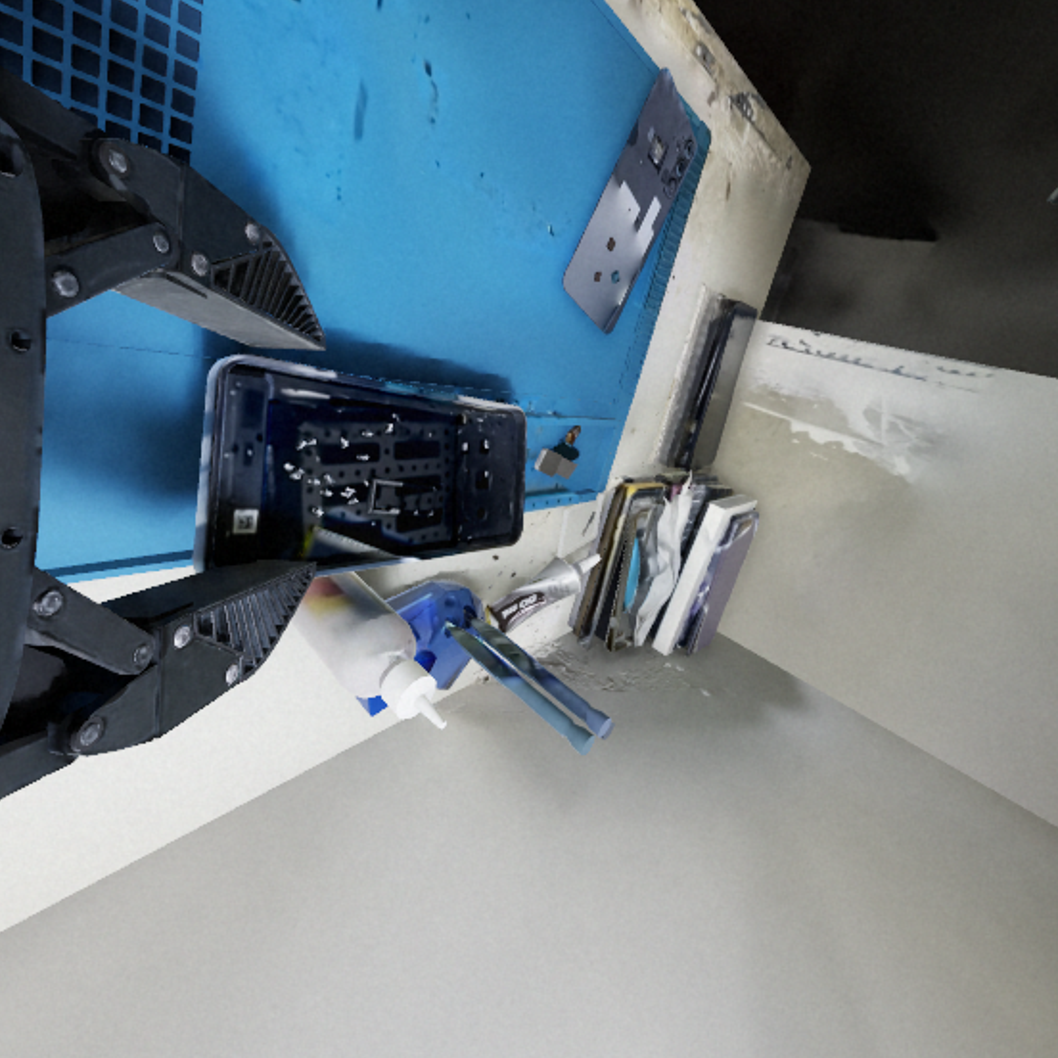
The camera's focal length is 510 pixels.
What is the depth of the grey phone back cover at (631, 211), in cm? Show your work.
True span ≈ 15.1 cm
Edge pixels: (584, 310), (682, 104)
Apparent span = sqrt((682 - 584)^2 + (310 - 104)^2) = 228 px
Depth = focal length * true span / apparent span = 510 * 15.1 / 228 = 33.8 cm
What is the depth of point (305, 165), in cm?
19.3
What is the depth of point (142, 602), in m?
0.12
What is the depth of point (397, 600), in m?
0.30
